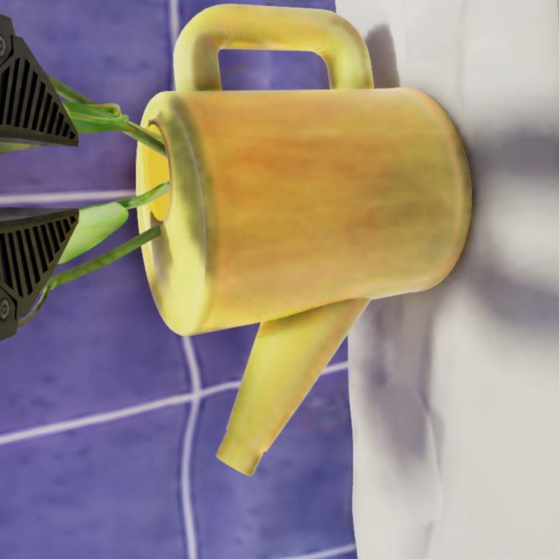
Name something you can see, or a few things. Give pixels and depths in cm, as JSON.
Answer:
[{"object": "yellow watering can", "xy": [279, 242], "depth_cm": 23.3}]

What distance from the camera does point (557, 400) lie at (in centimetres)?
24.5

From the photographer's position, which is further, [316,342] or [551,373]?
[316,342]

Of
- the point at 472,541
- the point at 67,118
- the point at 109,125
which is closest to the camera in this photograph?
the point at 67,118

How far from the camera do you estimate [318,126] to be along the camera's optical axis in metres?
0.244

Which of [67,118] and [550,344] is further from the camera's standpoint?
[550,344]

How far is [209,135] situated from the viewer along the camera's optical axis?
8.88 inches

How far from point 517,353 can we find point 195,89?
0.163 metres

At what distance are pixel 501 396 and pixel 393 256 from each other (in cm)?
7.3

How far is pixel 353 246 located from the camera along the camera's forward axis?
24.8 centimetres

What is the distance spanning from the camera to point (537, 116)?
23.0 centimetres

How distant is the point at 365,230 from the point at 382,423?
0.144 metres

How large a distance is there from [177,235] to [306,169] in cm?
5.5

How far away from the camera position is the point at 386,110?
0.858 ft

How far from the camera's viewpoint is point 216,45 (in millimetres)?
257

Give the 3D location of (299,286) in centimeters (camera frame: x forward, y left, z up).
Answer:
(24.8, -0.8, -0.2)

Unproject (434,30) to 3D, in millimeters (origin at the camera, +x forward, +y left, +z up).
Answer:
(271, -66, 106)

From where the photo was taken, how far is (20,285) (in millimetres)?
170
